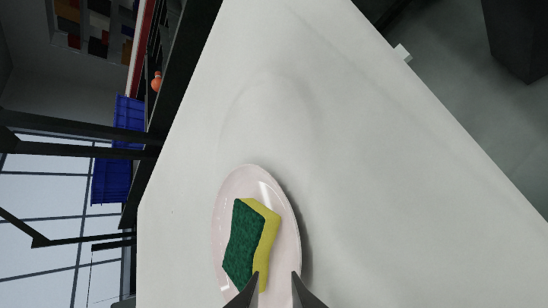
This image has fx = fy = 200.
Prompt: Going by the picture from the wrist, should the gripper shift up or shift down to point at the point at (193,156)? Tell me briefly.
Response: Up, as the camera sees it.

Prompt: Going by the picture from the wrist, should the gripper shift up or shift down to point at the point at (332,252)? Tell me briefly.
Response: Up, as the camera sees it.

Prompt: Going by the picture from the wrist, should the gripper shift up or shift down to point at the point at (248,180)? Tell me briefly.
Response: Up, as the camera sees it.

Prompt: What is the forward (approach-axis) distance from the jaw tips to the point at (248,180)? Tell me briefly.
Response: 113 mm from the fingertips.

